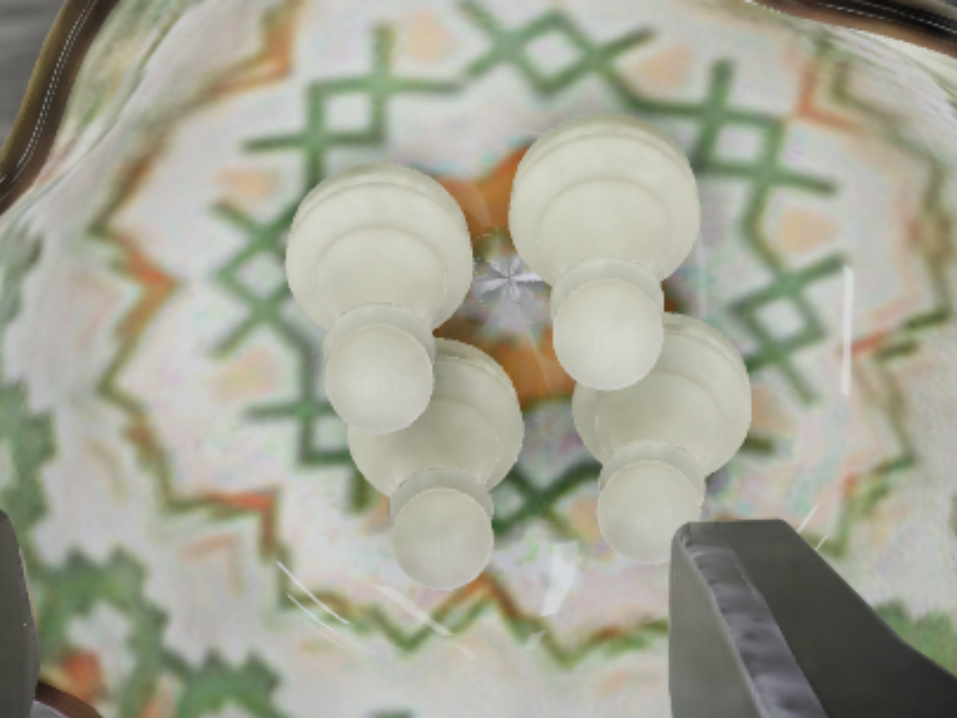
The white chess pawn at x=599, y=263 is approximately 0.015 meters in width.
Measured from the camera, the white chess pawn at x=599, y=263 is 0.140 meters away.
